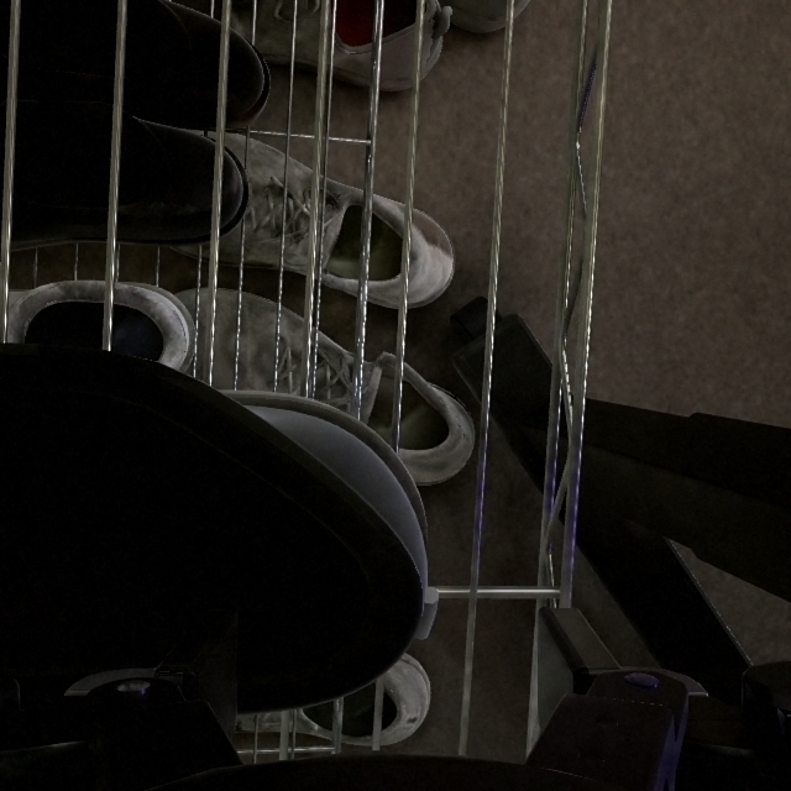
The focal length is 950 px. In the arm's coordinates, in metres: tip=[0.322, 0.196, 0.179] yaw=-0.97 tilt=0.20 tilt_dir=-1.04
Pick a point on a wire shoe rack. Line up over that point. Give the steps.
Wire shoe rack: pixel (567, 226)
Going straight down, the gripper lands at: (325, 542)
Gap right in the picture: about 0.095 m
Gap up in the picture: about 0.098 m
Picture right, in the arm's axes = (cos(yaw), sin(yaw)) = (cos(-0.97), sin(-0.97)) = (0.565, -0.825)
Picture up, in the arm's axes = (-sin(yaw), cos(yaw)) = (0.825, 0.565)
Move = gap right * picture right + gap up * picture up = 0.095 * (0.565, -0.825) + 0.098 * (0.825, 0.565) = (0.135, -0.023) m
Target = tip + move = (0.322, 0.196) + (0.135, -0.023) = (0.457, 0.173) m
Length of the move = sqrt(0.135^2 + (-0.023)^2) = 0.137 m
Lined up already (within 0.02 m)? 0.137 >= 0.02, so no
